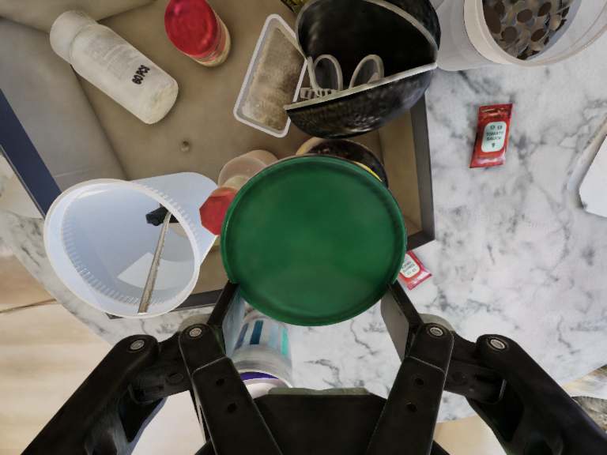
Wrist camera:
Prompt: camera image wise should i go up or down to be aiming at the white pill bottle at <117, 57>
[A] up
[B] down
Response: [A] up

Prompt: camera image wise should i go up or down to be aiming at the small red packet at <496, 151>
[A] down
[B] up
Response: [B] up

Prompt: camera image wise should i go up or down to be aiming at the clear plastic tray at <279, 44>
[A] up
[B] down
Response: [A] up

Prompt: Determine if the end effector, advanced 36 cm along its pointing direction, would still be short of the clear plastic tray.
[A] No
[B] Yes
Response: [A] No

